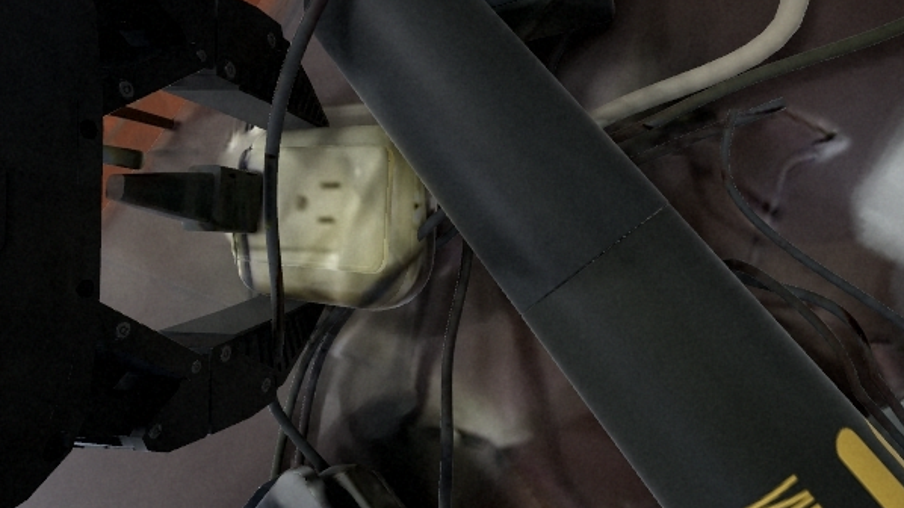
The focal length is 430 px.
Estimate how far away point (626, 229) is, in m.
0.095
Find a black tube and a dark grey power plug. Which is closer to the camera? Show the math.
Black tube: pixel (661, 374), depth ≈ 8.9 cm
Dark grey power plug: pixel (216, 200), depth ≈ 15.7 cm
Comparison: 8.9 < 15.7
Closer: black tube
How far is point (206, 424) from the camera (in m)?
0.116
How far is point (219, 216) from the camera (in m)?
0.157
